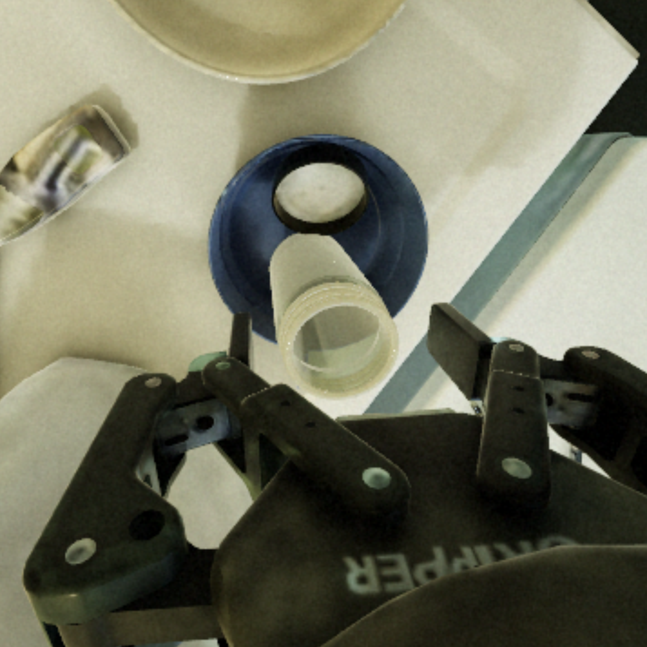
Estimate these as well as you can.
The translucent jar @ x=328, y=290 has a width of 42 mm.
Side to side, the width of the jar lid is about 51 mm.
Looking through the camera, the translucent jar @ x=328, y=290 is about 153 mm away.
